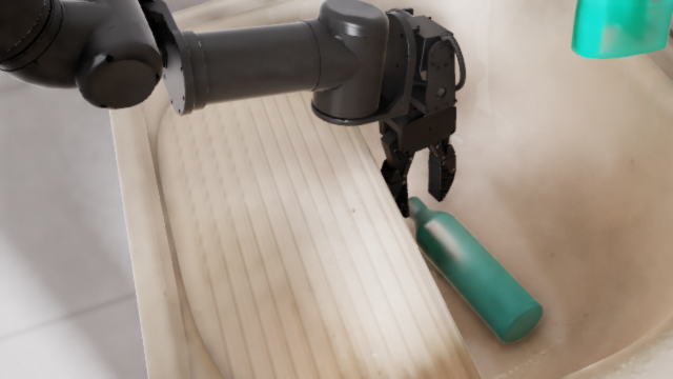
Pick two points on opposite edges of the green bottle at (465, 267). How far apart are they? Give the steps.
Real size: about 6.3 cm
Endpoints: (450, 283), (486, 248)
Size in the image = sqrt((486 - 450)^2 + (283 - 248)^2) = 50 px
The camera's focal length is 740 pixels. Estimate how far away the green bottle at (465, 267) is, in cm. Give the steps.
Distance = focal length * real size / size in the image = 740 * 6.3 / 50 = 93.2 cm
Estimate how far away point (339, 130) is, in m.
0.916
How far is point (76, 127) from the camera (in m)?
1.062
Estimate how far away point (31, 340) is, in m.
1.375
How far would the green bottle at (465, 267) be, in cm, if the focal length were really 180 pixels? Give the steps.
Distance = focal length * real size / size in the image = 180 * 6.3 / 50 = 22.7 cm
